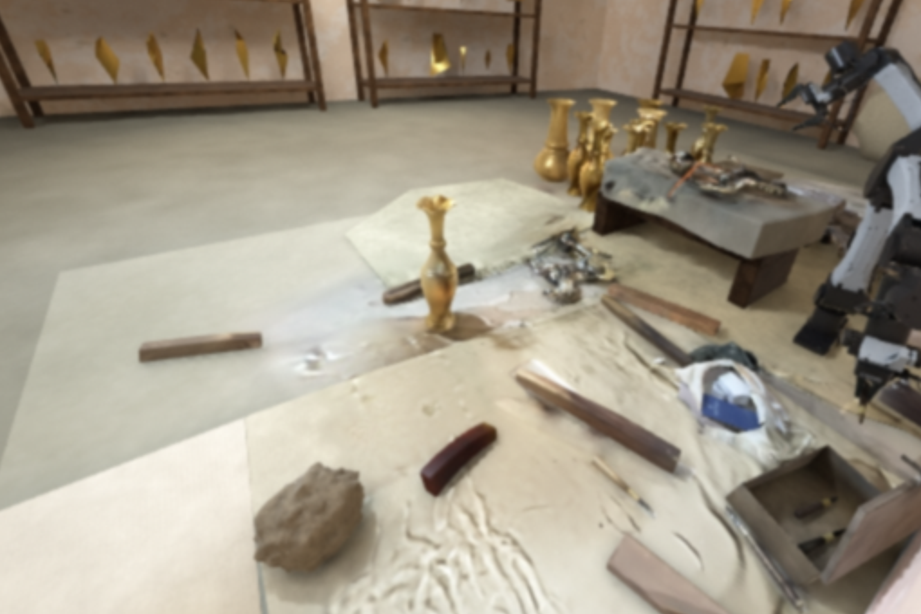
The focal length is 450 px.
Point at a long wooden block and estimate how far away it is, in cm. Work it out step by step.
Position in the image: (618, 427)
Opposite edges: (519, 368), (677, 462)
Apparent size = √((677 − 519)² + (462 − 368)²) = 184 px
Real size ≈ 30.7 cm
Distance from the camera = focal length × real size ÷ apparent size = 450 × 30.7 ÷ 184 = 75.1 cm
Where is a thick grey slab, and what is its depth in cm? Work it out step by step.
Position in the image: (705, 210)
Opposite edges: (603, 173), (819, 240)
Apparent size = √((819 − 603)² + (240 − 173)²) = 226 px
Real size ≈ 60.7 cm
Distance from the camera = focal length × real size ÷ apparent size = 450 × 60.7 ÷ 226 = 120.9 cm
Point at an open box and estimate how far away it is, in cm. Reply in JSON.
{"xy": [772, 502], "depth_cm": 68.2}
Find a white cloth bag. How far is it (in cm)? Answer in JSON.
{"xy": [757, 443], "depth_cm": 75.9}
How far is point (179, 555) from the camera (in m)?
0.574
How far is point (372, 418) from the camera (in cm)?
78.1
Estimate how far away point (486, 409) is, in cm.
81.4
